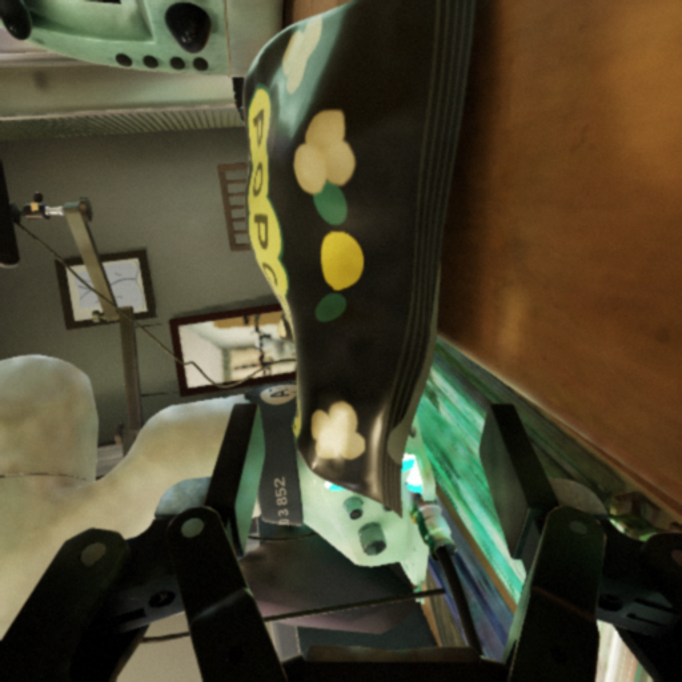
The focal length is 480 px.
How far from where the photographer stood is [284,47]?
13.0 centimetres

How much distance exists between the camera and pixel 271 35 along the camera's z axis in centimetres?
28.7

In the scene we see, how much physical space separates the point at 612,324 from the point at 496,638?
1.314 feet

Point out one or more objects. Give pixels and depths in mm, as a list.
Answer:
- black popcorn bag (370, 188): 106 mm

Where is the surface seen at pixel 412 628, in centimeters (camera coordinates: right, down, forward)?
(9.5, 38.4, 63.6)

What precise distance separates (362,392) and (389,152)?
58 mm

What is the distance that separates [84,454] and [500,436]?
39.5 cm

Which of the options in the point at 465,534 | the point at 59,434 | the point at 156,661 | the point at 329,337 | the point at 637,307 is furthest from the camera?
the point at 156,661

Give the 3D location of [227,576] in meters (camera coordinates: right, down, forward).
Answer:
(-0.022, 0.046, 0.092)

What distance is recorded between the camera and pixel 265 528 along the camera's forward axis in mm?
717

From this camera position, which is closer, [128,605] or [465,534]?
[128,605]

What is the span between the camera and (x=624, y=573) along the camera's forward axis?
0.322ft

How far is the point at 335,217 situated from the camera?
0.376 feet

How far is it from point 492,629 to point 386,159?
40.8cm

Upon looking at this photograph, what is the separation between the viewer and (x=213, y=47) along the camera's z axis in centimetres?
28.8

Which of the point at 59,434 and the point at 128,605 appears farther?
the point at 59,434

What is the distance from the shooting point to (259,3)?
10.40 inches

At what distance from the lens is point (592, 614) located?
0.279 feet
